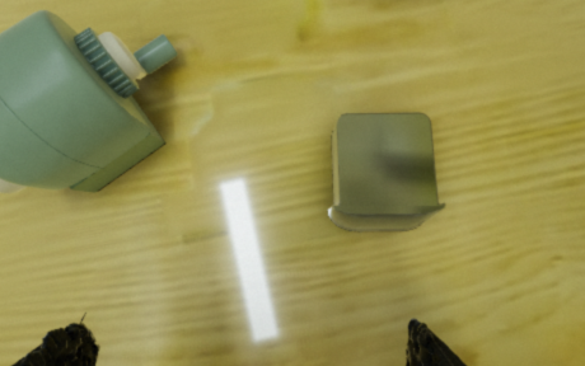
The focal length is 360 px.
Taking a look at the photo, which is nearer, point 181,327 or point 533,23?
point 181,327

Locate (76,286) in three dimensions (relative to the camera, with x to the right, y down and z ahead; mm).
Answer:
(-116, 55, 194)

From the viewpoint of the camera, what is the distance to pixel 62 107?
135 mm

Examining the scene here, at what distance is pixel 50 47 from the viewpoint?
0.130 metres

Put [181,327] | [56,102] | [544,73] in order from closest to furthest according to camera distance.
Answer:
1. [56,102]
2. [181,327]
3. [544,73]

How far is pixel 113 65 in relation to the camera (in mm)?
150

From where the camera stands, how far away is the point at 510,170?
203 mm

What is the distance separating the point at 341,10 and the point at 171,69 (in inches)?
4.36

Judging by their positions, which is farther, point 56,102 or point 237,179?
point 237,179

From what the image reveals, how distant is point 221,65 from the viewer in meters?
0.212

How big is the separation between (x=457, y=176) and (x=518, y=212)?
3.7 cm

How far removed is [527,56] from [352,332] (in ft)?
0.618

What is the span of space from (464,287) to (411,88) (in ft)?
0.374

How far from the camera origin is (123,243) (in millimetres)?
197

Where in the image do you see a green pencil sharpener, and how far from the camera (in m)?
[73,136], 0.143 m

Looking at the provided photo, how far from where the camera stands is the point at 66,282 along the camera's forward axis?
0.194 meters

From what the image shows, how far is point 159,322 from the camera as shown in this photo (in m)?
0.191

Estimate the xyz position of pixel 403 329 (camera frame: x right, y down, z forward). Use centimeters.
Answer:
(5.7, 7.5, 19.1)
